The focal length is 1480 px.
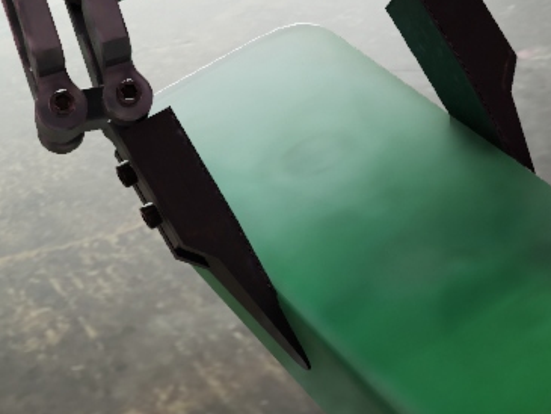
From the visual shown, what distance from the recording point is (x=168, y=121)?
29.7 centimetres

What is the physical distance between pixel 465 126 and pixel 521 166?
22mm

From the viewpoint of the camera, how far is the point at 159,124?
0.297 metres

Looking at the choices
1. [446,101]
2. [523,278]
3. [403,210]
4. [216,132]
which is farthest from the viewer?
[216,132]

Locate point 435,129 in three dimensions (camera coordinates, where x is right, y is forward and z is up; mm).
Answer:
(35, 325, 17)

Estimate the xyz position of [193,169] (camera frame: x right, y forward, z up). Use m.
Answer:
(-0.016, 0.296, 0.007)

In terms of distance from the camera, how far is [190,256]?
1.011 ft

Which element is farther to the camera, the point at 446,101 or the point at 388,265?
the point at 446,101

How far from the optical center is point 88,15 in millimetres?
293

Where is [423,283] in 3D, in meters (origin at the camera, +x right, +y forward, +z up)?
(0.028, 0.285, -0.015)

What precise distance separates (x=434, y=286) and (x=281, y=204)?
0.049m

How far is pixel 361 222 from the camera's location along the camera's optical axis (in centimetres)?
30.6

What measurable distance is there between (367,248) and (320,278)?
12mm

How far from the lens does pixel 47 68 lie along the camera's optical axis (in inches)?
11.40

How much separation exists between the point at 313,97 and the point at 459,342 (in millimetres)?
99

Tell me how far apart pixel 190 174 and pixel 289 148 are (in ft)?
0.151

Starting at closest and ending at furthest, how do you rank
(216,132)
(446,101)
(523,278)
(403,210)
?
1. (523,278)
2. (403,210)
3. (446,101)
4. (216,132)

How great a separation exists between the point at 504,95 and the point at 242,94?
77mm

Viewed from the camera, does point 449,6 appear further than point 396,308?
Yes

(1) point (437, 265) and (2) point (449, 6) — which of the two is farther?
(2) point (449, 6)

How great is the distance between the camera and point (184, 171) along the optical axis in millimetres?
296

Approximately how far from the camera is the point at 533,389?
25.4 centimetres

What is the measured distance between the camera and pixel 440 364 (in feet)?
0.872
